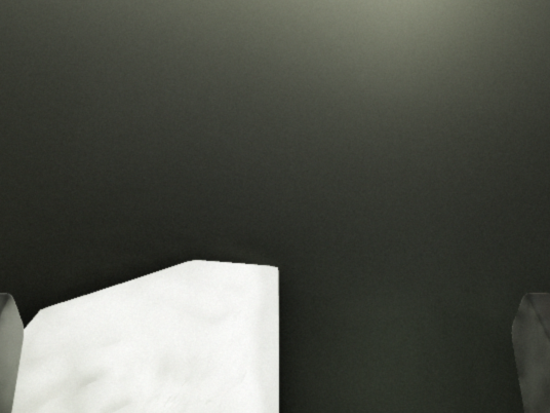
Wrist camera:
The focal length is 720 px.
From the lens, point [548, 253] is about 15.3 cm away.
The distance between the camera and point [250, 38] comes out to 14.6 cm.
The distance separating point [166, 240] and point [494, 169] is roughly 7.0 cm.
